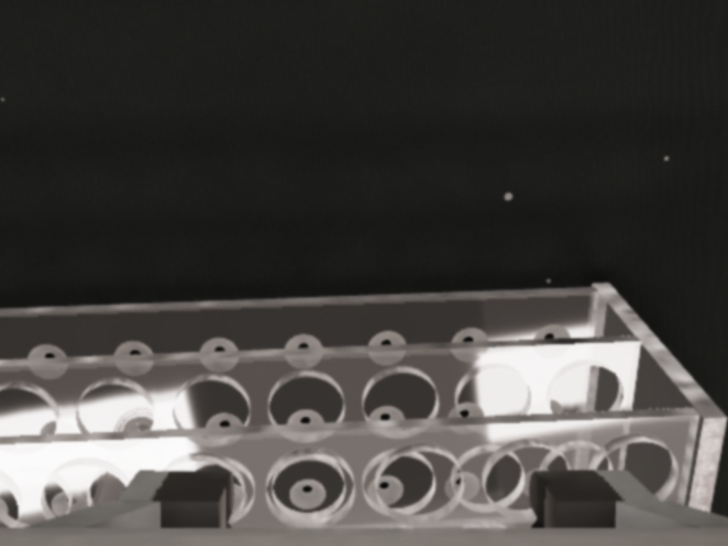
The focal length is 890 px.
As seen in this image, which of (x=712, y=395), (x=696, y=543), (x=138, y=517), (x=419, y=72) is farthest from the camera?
(x=712, y=395)

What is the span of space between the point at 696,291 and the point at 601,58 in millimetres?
77

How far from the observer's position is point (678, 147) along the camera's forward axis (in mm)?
248

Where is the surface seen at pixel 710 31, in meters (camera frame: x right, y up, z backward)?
(0.091, 0.063, -0.236)

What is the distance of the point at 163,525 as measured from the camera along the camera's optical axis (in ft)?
0.403

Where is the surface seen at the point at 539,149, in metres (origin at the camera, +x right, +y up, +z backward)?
(0.048, 0.034, -0.245)

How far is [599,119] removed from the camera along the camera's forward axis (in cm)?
24.3

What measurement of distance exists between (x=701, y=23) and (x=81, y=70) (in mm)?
161

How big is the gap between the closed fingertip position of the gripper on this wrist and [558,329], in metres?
0.131

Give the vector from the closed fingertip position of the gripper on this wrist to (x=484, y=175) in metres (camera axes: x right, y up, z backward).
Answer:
(0.030, 0.066, -0.103)

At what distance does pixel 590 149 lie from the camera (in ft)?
0.807

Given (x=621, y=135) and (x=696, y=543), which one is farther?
(x=621, y=135)

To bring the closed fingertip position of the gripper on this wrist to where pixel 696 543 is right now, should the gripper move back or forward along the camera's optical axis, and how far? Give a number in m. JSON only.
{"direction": "back", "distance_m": 0.058}

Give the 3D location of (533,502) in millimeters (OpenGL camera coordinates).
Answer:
(26, -36, -139)

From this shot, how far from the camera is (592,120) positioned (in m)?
0.243

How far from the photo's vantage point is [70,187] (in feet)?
0.777

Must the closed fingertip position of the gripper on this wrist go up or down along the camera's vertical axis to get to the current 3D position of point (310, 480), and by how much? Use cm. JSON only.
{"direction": "down", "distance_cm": 2.5}

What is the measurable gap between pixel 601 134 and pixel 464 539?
18.0 cm

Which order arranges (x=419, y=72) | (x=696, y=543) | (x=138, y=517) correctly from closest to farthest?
(x=696, y=543) → (x=138, y=517) → (x=419, y=72)

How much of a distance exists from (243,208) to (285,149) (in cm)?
2.0

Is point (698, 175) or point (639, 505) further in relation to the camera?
point (698, 175)

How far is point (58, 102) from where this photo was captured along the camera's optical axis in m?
0.228

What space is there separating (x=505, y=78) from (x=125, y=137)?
10.2 centimetres

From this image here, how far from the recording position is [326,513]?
0.786ft

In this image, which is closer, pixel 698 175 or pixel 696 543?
pixel 696 543

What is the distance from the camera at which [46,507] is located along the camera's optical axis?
192 mm

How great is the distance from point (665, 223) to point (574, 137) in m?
0.039
